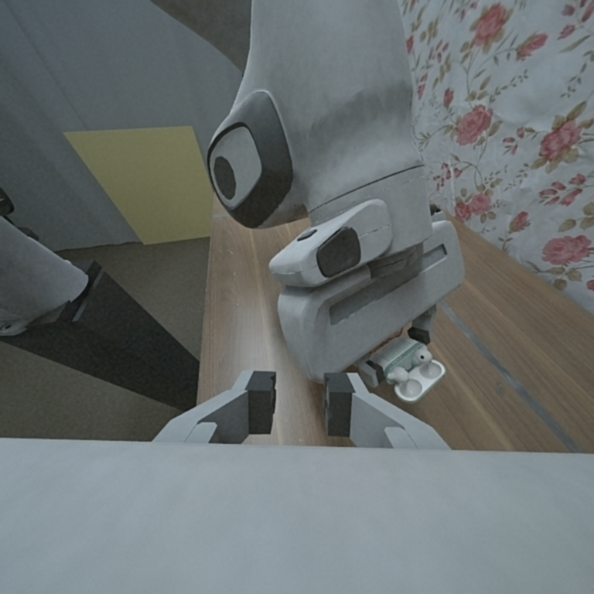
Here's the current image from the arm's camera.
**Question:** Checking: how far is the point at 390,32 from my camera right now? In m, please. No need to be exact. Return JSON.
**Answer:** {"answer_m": 0.10}

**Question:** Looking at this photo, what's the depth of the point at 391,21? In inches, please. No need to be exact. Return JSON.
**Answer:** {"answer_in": 4}

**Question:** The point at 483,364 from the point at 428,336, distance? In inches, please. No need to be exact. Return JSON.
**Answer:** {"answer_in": 8}

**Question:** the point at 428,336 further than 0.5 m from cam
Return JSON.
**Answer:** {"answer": false}

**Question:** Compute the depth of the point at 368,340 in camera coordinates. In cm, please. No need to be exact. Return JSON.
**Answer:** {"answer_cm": 16}

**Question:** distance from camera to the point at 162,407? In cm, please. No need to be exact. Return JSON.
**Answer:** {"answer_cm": 105}

